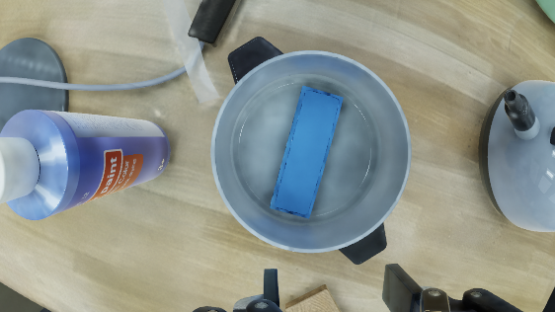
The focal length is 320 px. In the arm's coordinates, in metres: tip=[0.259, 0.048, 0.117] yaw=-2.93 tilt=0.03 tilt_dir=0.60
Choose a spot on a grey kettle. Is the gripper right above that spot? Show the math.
Grey kettle: at (533, 128)
Where the gripper would land: (313, 232)
Offset right in the picture ≈ 0.158 m
Offset up in the picture ≈ 0.088 m
Picture right, in the arm's axes = (cos(yaw), sin(yaw)) = (cos(-2.93), sin(-2.93)) = (-0.978, -0.210)
Picture up, in the arm's axes = (-sin(yaw), cos(yaw)) = (0.210, -0.978)
Move = offset right * picture right + offset up * picture up = 0.158 * (-0.978, -0.210) + 0.088 * (0.210, -0.978) = (-0.136, -0.119) m
Target = tip + move = (0.259, 0.048) + (-0.136, -0.119) = (0.123, -0.071) m
Length of the move = sqrt((-0.136)^2 + (-0.119)^2) = 0.181 m
Lined up (within 0.02 m)? 0.181 >= 0.02, so no
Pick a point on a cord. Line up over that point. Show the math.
Cord: at (206, 19)
Where the gripper would land: (313, 232)
Offset right in the picture ≈ -0.076 m
Offset up in the picture ≈ 0.173 m
Picture right, in the arm's axes = (cos(yaw), sin(yaw)) = (cos(-2.93), sin(-2.93)) = (-0.978, -0.210)
Picture up, in the arm's axes = (-sin(yaw), cos(yaw)) = (0.210, -0.978)
Move = offset right * picture right + offset up * picture up = -0.076 * (-0.978, -0.210) + 0.173 * (0.210, -0.978) = (0.111, -0.153) m
Target = tip + move = (0.259, 0.048) + (0.111, -0.153) = (0.370, -0.105) m
Length of the move = sqrt(0.111^2 + (-0.153)^2) = 0.189 m
Already lined up (within 0.02 m)? 0.189 >= 0.02, so no
